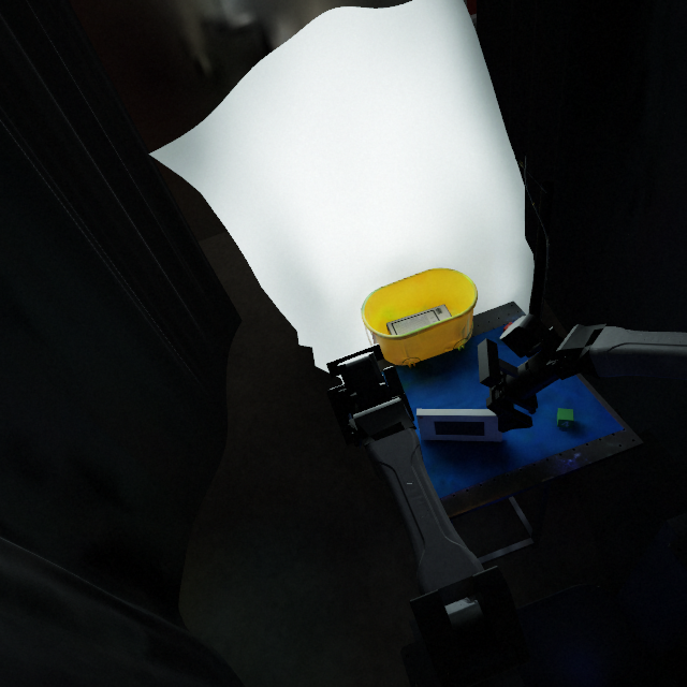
1. When you look at this photo, can you tell me which of the two, the spot at (602,434) or the spot at (452,275), is positioned farther away from the camera that took it?
the spot at (452,275)
2. Estimate the camera's range to the yellow bin seen at (438,334).
112.8 centimetres
3. How far does the camera sit from the box seen at (437,425)?
99.1 centimetres
